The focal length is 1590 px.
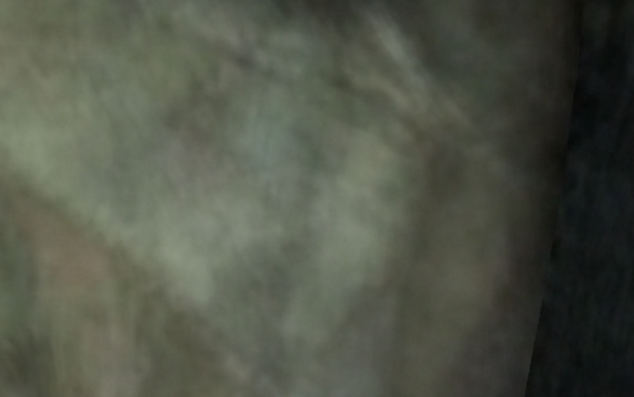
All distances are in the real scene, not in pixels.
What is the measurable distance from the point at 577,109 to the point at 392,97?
23mm

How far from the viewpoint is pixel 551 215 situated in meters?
0.188

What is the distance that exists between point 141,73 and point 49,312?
0.105ft

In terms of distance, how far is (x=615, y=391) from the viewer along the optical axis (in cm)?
15.1

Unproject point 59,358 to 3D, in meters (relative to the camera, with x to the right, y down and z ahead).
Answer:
(-0.032, 0.020, 0.194)

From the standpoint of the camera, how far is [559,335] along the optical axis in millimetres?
164

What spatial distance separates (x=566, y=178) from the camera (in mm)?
171

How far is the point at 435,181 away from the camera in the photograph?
0.189 metres

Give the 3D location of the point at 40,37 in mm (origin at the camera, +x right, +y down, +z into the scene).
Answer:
(-32, -19, 184)

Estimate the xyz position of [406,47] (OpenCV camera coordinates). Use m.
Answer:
(0.010, -0.017, 0.189)

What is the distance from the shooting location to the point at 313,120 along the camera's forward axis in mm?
191

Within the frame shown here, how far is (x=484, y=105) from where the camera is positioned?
0.189 meters

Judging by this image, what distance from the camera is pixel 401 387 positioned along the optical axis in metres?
0.190

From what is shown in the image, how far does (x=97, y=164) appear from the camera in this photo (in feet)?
0.604

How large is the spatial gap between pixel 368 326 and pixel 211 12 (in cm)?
4.1
